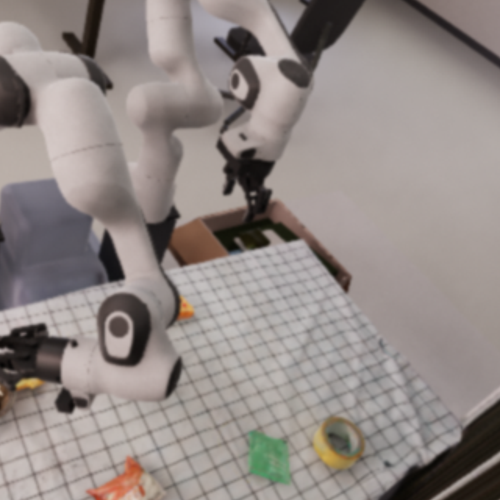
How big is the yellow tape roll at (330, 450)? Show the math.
Physical span ≈ 11.0 cm
Edges: (323, 461), (354, 424)
Span in the image = √((354 - 323)² + (461 - 424)²) = 48 px
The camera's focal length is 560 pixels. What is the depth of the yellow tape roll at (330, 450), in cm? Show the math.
Distance = focal length × physical span / span in the image = 560 × 11.0 / 48 = 128.3 cm
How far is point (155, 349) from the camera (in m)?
0.844
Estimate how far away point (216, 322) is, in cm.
139.9
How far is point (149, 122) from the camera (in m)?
1.332
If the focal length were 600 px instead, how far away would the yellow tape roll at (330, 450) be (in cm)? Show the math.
Distance = focal length × physical span / span in the image = 600 × 11.0 / 48 = 137.5 cm
